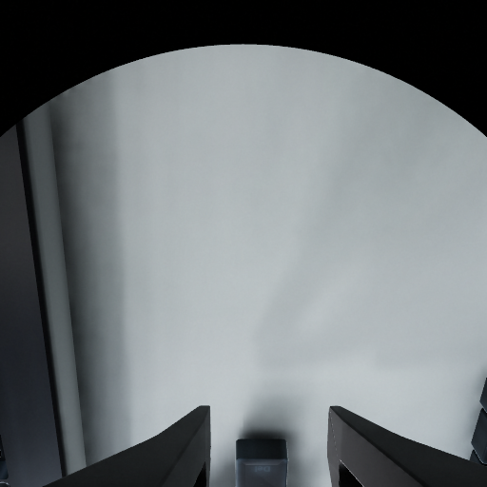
Depth aside, aligning with the spot at column 311, row 331 needs a move of 1.3 cm right and 1.8 cm up.
The forward offset of the spot at column 474, row 150 from the gripper's fingertips along the tool axis is 1.0 cm.
Pointing the fingers straight at the spot at column 474, row 150 calls for a shift of 5.0 cm right and 6.9 cm up.
You point straight at the spot at column 176, row 109 after moving 2.2 cm left and 7.9 cm up.
